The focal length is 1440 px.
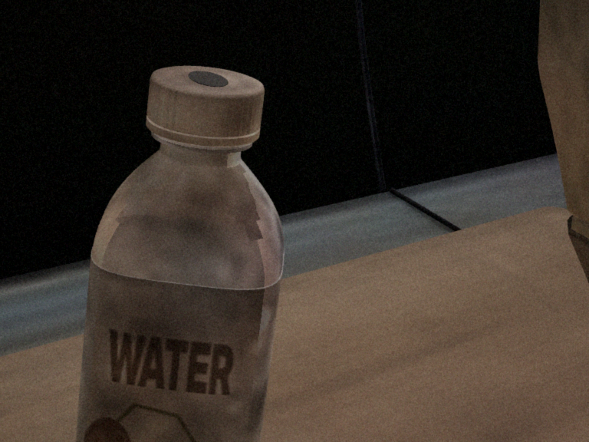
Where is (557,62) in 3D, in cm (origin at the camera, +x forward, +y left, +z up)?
(25.4, -4.7, 2.8)

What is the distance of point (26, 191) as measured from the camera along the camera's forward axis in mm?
959

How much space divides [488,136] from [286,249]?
1.340 feet

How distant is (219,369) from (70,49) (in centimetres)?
55.2

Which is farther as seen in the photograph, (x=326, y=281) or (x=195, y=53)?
(x=195, y=53)

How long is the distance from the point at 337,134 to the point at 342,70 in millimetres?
55

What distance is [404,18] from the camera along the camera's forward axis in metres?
1.200

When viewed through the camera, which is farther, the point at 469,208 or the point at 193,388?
the point at 469,208

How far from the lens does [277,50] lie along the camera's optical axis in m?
1.097

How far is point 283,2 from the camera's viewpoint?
1.085 m

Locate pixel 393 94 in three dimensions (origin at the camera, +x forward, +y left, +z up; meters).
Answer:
(1.223, -0.084, 0.107)

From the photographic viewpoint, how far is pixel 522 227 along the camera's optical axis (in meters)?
1.026

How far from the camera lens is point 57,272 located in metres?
0.902

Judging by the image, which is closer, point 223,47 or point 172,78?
point 172,78

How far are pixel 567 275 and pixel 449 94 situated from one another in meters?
0.372

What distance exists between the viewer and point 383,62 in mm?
1198

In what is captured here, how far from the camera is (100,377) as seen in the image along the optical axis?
1.435 feet
